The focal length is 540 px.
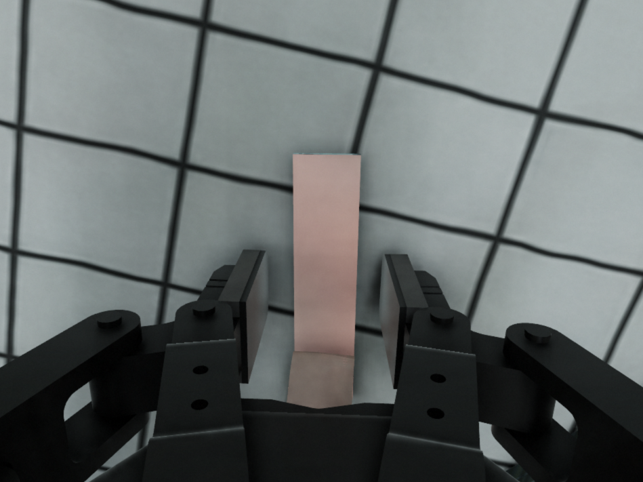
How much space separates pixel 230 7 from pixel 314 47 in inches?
0.93

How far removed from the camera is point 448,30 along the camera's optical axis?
13.7cm

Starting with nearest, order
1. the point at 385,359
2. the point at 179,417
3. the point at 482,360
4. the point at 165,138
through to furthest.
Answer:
1. the point at 179,417
2. the point at 482,360
3. the point at 165,138
4. the point at 385,359

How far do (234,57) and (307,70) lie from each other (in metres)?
0.020

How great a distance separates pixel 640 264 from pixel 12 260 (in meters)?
0.187

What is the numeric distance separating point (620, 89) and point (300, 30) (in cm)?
8.5

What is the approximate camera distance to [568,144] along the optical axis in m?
0.146

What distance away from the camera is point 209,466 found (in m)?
0.064

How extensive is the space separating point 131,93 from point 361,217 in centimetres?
7.2

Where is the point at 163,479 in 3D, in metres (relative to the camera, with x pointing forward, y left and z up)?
(0.061, 0.018, -0.027)

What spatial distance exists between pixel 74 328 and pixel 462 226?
10.4 cm

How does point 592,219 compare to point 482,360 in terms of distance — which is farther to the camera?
point 592,219

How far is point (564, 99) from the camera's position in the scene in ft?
0.467

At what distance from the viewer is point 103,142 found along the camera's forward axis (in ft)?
0.490

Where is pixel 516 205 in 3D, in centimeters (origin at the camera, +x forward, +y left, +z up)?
(15.3, -5.5, 1.0)

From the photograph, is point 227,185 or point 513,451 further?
point 227,185

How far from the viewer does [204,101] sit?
0.145 metres

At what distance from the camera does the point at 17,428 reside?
85 mm

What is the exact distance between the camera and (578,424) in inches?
3.64

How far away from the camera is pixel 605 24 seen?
13.6 cm

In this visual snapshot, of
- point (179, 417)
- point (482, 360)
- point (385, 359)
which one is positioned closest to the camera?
point (179, 417)

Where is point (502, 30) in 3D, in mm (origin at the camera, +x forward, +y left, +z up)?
(137, -46, 54)

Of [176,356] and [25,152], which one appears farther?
[25,152]
